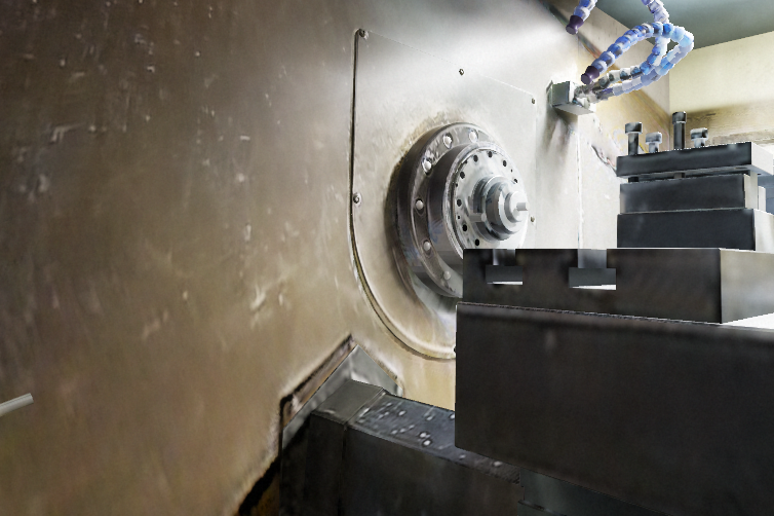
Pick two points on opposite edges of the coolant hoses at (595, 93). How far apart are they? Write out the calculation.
Real size ~ 9.6 cm
Endpoints: (552, 103), (621, 87)
Size in the image = sqrt((621 - 552)**2 + (103 - 87)**2) = 71 px
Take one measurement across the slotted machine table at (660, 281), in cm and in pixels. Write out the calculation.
Real size ~ 2.9 cm
Endpoints: (660, 247), (660, 318)
Size in the image = 318 - 247 = 71 px
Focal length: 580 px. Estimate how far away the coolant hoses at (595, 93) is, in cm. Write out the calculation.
Distance from the camera = focal length * real size / size in the image = 580 * 9.6 / 71 = 78.4 cm
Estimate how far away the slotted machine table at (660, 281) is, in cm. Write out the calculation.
Distance from the camera = focal length * real size / size in the image = 580 * 2.9 / 71 = 23.7 cm
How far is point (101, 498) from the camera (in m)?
0.39
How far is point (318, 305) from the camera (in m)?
0.53
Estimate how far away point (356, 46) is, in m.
0.56
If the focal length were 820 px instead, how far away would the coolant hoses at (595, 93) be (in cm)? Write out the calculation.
Distance from the camera = focal length * real size / size in the image = 820 * 9.6 / 71 = 110.9 cm
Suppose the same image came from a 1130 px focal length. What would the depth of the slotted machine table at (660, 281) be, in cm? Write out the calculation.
Distance from the camera = focal length * real size / size in the image = 1130 * 2.9 / 71 = 46.2 cm
